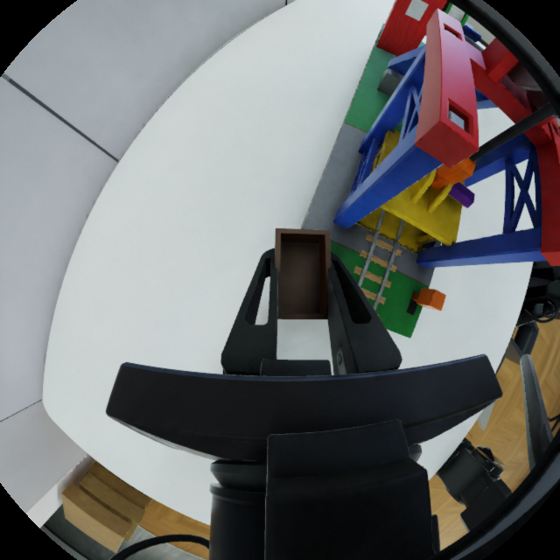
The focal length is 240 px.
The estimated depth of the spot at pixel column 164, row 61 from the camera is 0.166 metres.
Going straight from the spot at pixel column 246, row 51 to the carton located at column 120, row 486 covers 1.446 metres.
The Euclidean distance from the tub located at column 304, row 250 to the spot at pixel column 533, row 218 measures 0.123 metres.
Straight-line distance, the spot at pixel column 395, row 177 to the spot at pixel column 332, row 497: 0.094 metres.
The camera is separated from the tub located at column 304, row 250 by 0.123 metres.
